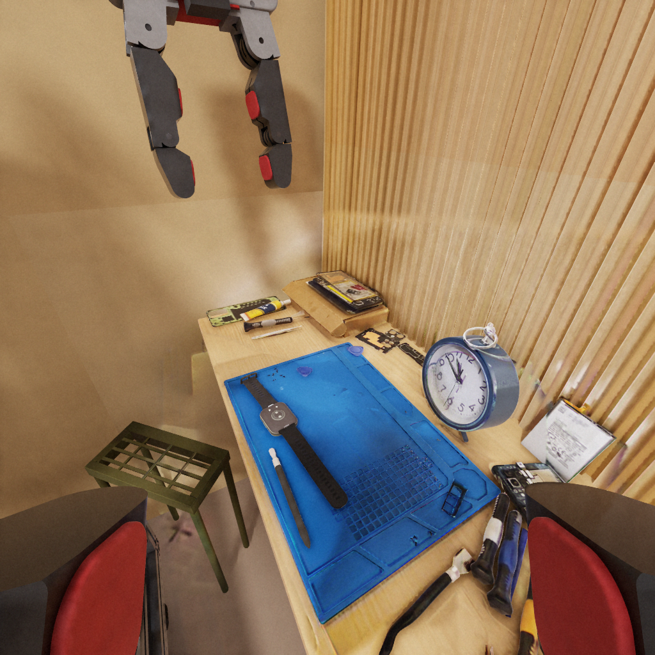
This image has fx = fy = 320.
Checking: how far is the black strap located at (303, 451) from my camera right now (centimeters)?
38.1 centimeters.
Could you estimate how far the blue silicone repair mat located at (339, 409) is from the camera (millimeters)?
About 447 millimeters from the camera.
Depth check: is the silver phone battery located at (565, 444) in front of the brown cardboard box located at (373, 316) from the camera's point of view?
Yes.
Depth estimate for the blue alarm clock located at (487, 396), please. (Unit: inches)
It's about 13.9 inches away.
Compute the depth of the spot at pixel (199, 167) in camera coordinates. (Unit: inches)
That's 24.5 inches.
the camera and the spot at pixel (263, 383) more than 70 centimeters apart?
No.
